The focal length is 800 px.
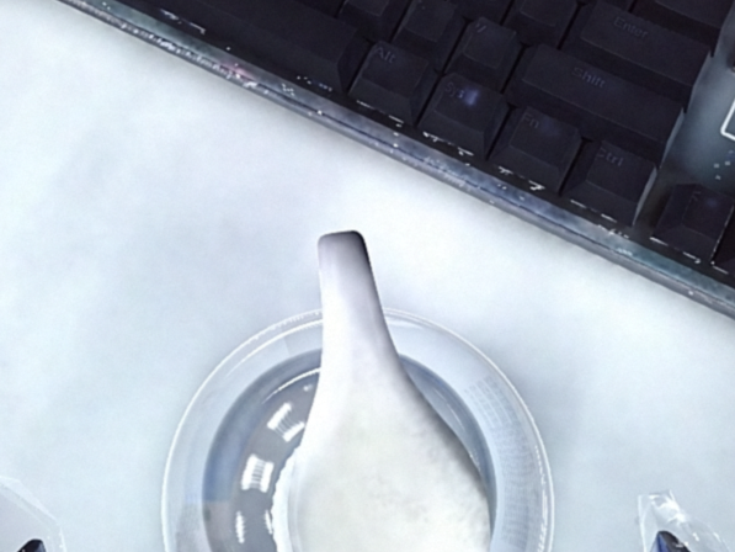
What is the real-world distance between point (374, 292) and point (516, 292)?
0.175 meters

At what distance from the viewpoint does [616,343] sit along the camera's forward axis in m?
0.259

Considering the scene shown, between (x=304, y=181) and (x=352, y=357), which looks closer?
(x=352, y=357)

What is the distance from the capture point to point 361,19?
9.51 inches

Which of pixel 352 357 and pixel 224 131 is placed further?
pixel 224 131

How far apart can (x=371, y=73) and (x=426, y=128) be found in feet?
0.078

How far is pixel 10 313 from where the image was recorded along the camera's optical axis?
25.1cm

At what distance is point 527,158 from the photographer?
0.233 metres

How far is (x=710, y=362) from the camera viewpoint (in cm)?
25.9

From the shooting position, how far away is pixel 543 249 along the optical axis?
0.265m

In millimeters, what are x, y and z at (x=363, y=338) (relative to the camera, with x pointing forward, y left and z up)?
(90, 0, -7)

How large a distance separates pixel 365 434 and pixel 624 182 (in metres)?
0.167

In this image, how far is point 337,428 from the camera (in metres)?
0.087

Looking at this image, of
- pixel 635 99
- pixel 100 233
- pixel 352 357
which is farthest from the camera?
pixel 100 233

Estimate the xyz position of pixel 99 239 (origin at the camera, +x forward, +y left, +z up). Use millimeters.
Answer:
(258, 88, 12)

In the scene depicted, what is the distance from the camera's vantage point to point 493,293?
261 millimetres

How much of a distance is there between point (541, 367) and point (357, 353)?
17.7cm

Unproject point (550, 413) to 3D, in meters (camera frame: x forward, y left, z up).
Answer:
(0.253, -0.057, -0.043)

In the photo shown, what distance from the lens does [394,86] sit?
9.28 inches

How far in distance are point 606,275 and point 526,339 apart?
3.5cm

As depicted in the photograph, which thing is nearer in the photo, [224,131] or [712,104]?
[712,104]

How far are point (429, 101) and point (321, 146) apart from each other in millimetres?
41

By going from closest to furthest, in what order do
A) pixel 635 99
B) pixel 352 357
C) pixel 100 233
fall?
pixel 352 357, pixel 635 99, pixel 100 233
